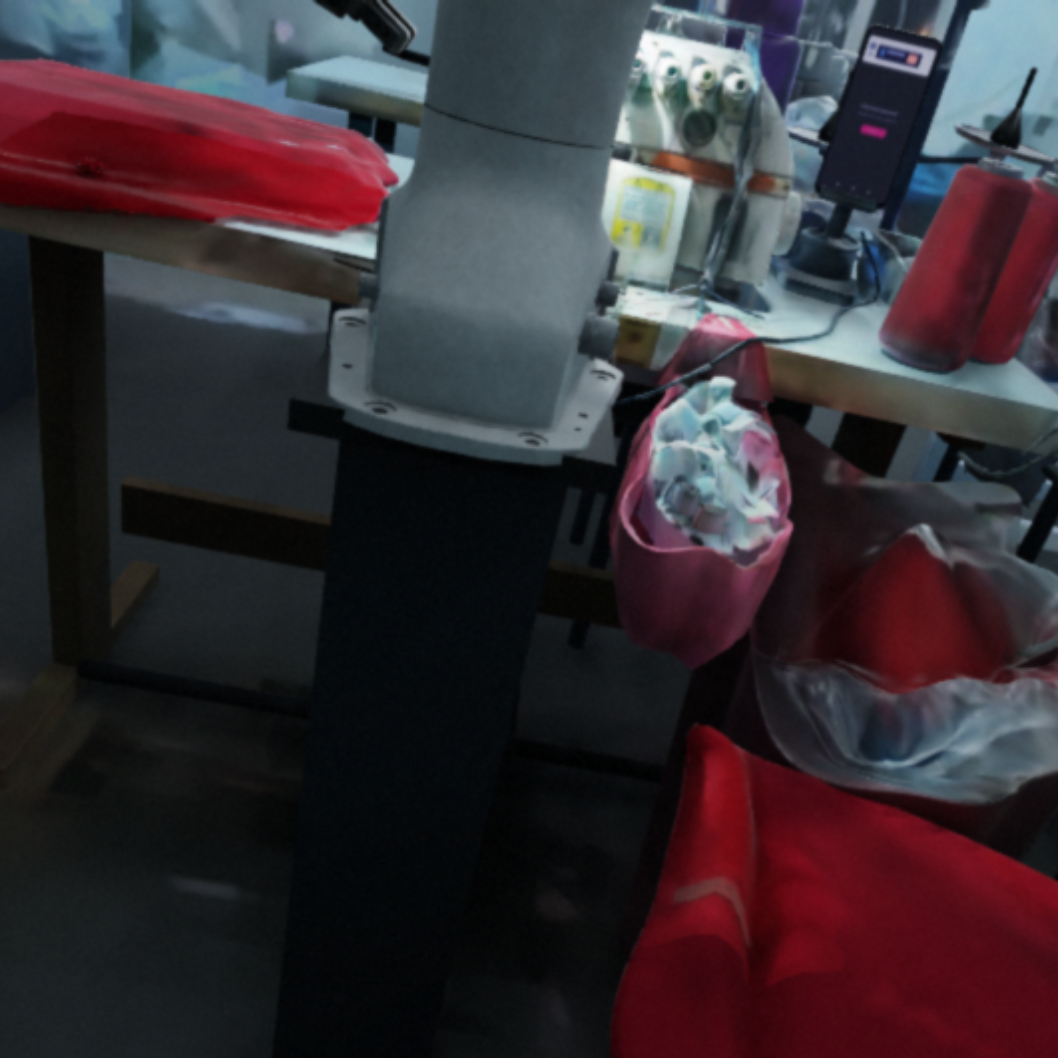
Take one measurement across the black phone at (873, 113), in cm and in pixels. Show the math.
Physical size ≈ 7.7 cm
Endpoints: (843, 103), (914, 128)
Size in the image = √((914 − 843)² + (128 − 103)²) = 75 px
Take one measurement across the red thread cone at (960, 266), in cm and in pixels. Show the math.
Physical size ≈ 7.1 cm
Endpoints: (918, 249), (997, 281)
Size in the image = √((997 − 918)² + (281 − 249)²) = 85 px
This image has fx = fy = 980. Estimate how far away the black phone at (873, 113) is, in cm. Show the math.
Distance = focal length × physical size / size in the image = 980 × 7.7 / 75 = 100.6 cm
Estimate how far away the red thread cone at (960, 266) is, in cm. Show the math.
Distance = focal length × physical size / size in the image = 980 × 7.1 / 85 = 81.9 cm
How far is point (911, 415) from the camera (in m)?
0.863
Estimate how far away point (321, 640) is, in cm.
65.8
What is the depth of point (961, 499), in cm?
92.5
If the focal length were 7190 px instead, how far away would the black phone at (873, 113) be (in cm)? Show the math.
Distance = focal length × physical size / size in the image = 7190 × 7.7 / 75 = 738.2 cm
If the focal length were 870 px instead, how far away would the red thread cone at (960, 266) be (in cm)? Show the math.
Distance = focal length × physical size / size in the image = 870 × 7.1 / 85 = 72.7 cm
